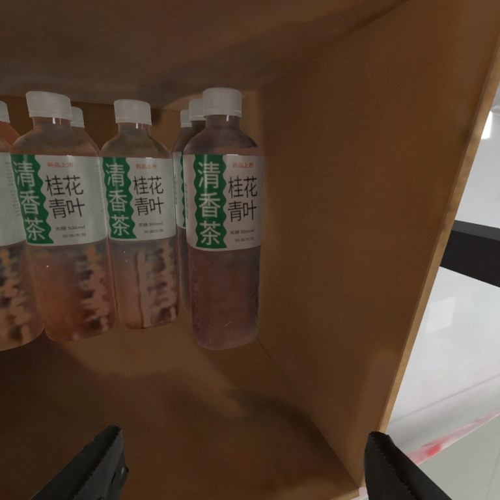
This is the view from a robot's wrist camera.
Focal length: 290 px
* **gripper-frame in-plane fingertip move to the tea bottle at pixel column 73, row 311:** left: 147 mm, then down: 55 mm
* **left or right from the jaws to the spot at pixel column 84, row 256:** left
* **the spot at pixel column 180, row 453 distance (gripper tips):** 118 mm
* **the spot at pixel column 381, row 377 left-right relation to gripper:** right
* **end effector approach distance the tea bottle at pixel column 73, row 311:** 159 mm
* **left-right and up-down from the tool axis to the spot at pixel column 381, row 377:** right: 60 mm, then down: 17 mm
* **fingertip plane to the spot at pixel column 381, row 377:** 43 mm
